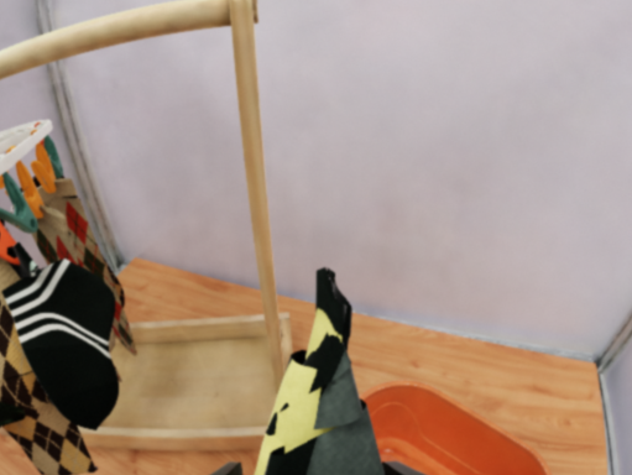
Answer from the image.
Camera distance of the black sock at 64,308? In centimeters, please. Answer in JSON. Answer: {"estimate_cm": 24.6}
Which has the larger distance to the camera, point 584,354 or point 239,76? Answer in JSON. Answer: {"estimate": "point 584,354"}
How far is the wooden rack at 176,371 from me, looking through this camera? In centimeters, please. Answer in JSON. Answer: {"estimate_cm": 62.0}
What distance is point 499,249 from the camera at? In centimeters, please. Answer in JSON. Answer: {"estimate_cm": 59.2}
